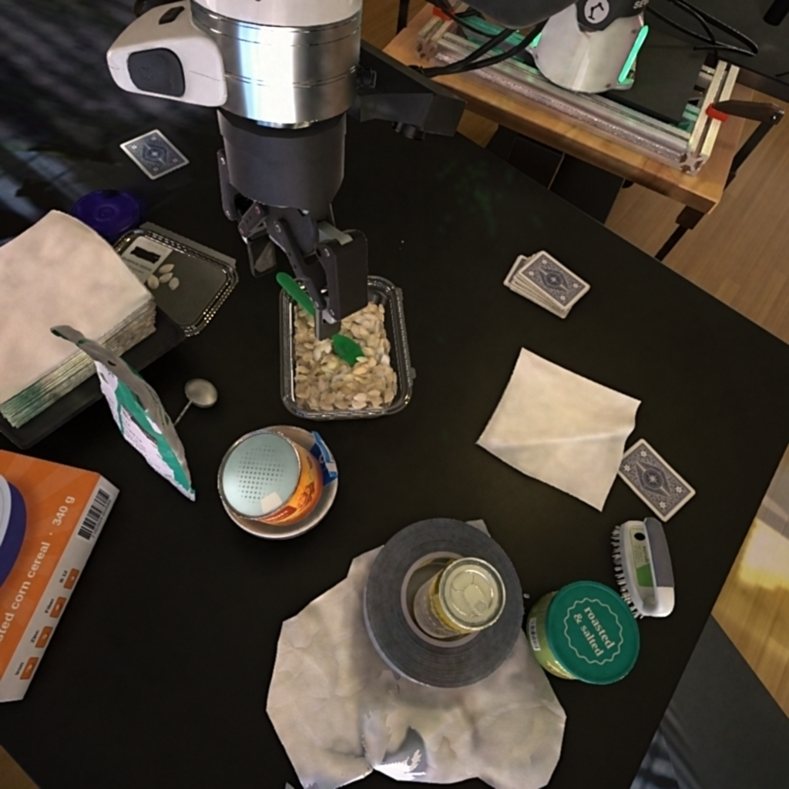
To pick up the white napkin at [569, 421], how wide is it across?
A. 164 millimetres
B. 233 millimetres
A. 164 millimetres
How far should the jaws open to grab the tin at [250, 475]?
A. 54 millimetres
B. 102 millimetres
B. 102 millimetres
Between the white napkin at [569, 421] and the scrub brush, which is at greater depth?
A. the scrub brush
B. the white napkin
B. the white napkin
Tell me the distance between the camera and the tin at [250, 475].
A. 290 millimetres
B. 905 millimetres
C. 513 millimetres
C. 513 millimetres
